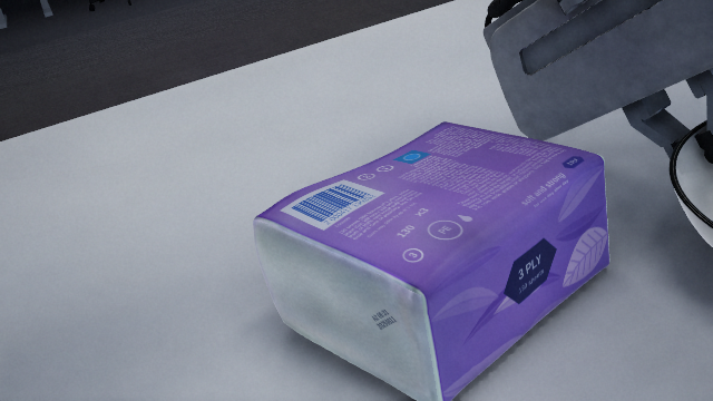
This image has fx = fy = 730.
Query: hey which is further back, the point at (194, 349) or the point at (484, 10)
Use a full sentence.
Result: In terms of distance to the camera, between the point at (194, 349) and the point at (484, 10) the larger belongs to the point at (484, 10).
Query: What distance is the purple tissue pack @ (377, 276) from the camera at? Use a full sentence.
Result: Measured from the camera, the purple tissue pack @ (377, 276) is 27.8 centimeters away.
Query: Roughly how far is the point at (485, 80) from the purple tissue pack @ (377, 276) in the actual scene? Use a full sentence.
Result: The 3D distance between the point at (485, 80) and the purple tissue pack @ (377, 276) comes to 38.9 centimeters.
